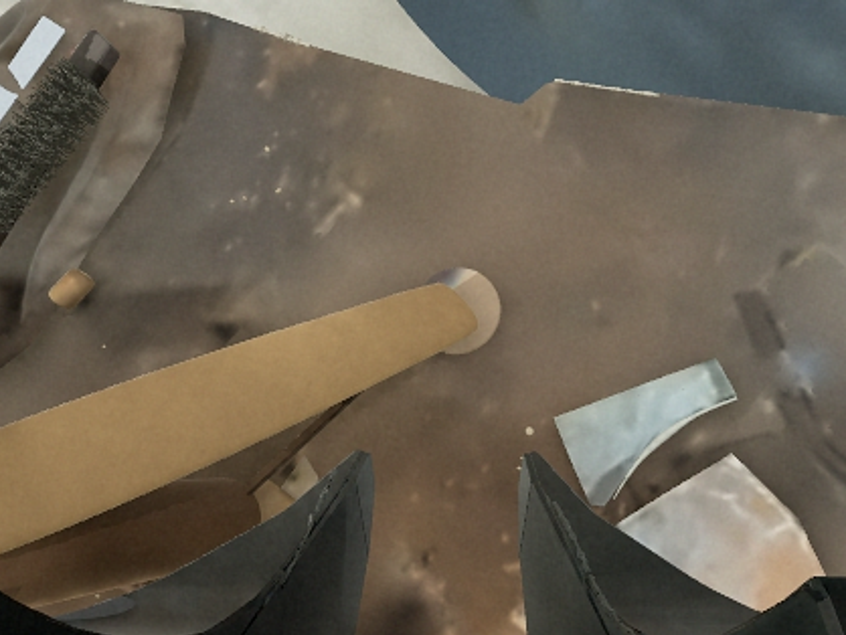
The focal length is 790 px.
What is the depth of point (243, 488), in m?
0.349
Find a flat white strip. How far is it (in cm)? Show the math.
Position in the image: (23, 73)
Opposite edges: (16, 78), (54, 23)
Span in the image = √((54 - 16)² + (78 - 23)²) = 67 px
Actual span ≈ 3.4 cm
Depth = focal length · actual span / span in the image = 790 · 3.4 / 67 = 40.1 cm
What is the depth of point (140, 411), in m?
0.229
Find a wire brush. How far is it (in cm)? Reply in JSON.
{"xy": [17, 172], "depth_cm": 36.0}
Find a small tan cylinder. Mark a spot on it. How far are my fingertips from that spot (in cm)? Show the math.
Where the fingertips would meet: at (445, 444), depth ≈ 14.1 cm
Small tan cylinder: at (67, 284), depth ≈ 38.5 cm
Ahead = object depth - fingertip depth = 38.5 - 14.1 = 24.4 cm
Right of the fingertips ≈ -20.6 cm
Down from the fingertips ≈ -4.1 cm
Distance = √(ahead² + right² + down²) = √(24.4² + (-20.6)² + (-4.1)²) = 32.2 cm
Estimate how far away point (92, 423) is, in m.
0.218
